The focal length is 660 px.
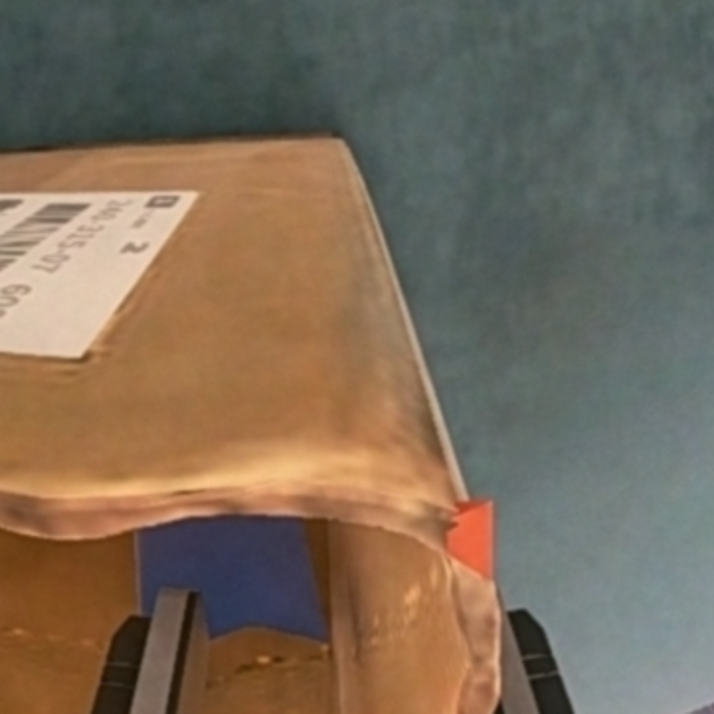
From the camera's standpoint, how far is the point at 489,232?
8.26 inches

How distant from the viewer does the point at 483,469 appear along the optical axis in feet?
0.85

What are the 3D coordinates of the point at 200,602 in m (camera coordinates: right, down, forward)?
(-0.026, 0.044, 0.109)

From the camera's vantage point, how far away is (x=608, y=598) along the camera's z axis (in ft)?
1.04

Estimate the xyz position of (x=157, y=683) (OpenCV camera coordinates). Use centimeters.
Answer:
(-2.8, 5.1, 8.9)

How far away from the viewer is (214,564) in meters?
0.16

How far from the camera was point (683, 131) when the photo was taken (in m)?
0.20

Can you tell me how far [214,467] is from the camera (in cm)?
5.3

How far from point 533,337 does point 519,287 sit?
0.02m

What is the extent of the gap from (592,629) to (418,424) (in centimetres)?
32.8

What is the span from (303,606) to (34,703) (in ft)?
0.29

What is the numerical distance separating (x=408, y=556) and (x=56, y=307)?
6.2cm

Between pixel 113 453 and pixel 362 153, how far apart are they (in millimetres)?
157

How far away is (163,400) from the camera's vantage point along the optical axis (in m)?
0.06

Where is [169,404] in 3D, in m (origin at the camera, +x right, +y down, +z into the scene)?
(-0.018, 0.005, 0.063)

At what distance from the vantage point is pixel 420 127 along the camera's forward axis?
191 mm

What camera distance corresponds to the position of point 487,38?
0.18m
